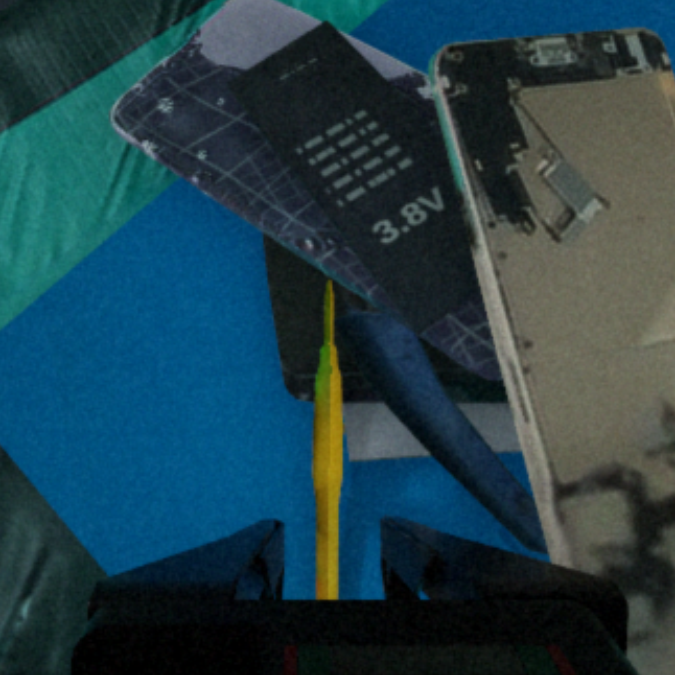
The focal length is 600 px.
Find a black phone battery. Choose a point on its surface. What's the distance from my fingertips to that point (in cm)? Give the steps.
Where the fingertips would meet: pixel (333, 548), depth ≈ 15.9 cm
Black phone battery: pixel (327, 103), depth ≈ 18.6 cm
Ahead = object depth − fingertip depth = 18.6 − 15.9 = 2.7 cm
Right of the fingertips ≈ -0.1 cm
Down from the fingertips ≈ -12.6 cm
Total distance = √(ahead² + right² + down²) = √(2.7² + (-0.1)² + (-12.6)²) = 12.9 cm
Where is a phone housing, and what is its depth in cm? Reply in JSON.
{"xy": [644, 419], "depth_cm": 14.8}
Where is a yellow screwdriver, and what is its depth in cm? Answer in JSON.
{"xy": [327, 533], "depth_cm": 17.7}
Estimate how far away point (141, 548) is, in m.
0.193
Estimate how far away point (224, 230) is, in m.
0.213
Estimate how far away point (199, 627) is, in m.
0.077
